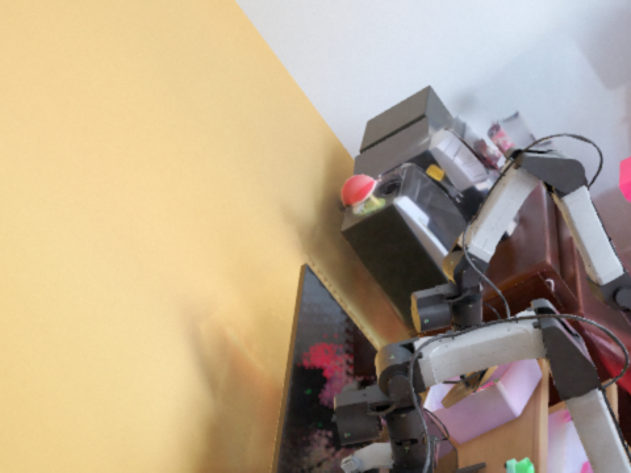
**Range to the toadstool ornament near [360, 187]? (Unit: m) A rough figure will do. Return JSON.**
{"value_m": 3.2}

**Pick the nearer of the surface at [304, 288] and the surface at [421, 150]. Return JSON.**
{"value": "surface at [304, 288]"}

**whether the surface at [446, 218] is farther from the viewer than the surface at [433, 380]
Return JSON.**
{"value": true}

